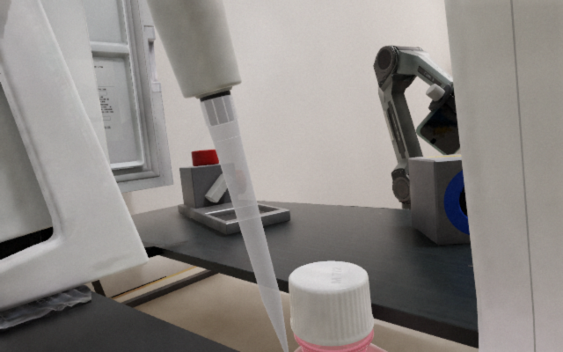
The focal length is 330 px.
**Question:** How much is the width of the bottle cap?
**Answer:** Approximately 37 millimeters

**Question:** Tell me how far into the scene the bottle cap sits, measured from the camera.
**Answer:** Approximately 143 millimeters

